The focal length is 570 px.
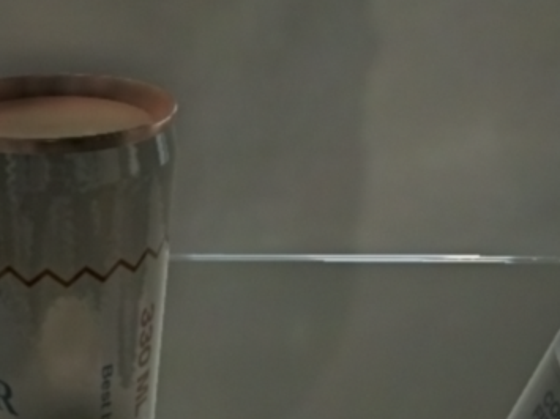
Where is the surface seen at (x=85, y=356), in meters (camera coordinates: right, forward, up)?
(-0.042, 0.120, -0.032)

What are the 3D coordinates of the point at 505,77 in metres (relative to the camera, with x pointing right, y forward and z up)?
(0.054, 0.196, 0.033)

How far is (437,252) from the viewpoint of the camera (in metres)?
0.22

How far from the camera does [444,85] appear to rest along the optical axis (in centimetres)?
19.2

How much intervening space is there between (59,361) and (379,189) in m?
0.12

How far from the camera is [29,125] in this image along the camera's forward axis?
11.8 cm

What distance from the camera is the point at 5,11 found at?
0.15m

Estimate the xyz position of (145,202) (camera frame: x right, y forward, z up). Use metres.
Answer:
(-0.027, 0.116, 0.002)

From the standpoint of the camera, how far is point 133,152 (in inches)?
4.35

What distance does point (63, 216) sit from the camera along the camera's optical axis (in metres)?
0.10

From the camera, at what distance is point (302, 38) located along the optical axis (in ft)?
0.57

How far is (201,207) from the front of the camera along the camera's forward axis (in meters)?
0.19

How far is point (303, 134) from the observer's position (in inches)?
7.36
